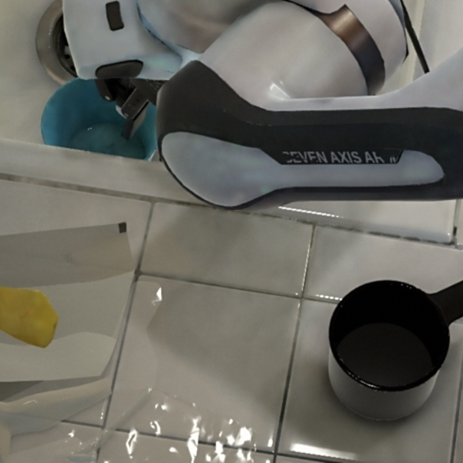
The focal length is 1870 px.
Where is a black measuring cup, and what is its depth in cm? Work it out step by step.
Position in the image: (409, 349)
Endpoints: (368, 282), (448, 350)
Size in the image = sqrt((448 - 368)^2 + (350 - 282)^2) = 105 px
True size ≈ 6.8 cm
Distance = focal length * true size / size in the image = 1870 * 6.8 / 105 = 121.1 cm
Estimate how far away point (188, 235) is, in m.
1.27
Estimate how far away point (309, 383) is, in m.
1.22
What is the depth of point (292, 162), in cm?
107.2
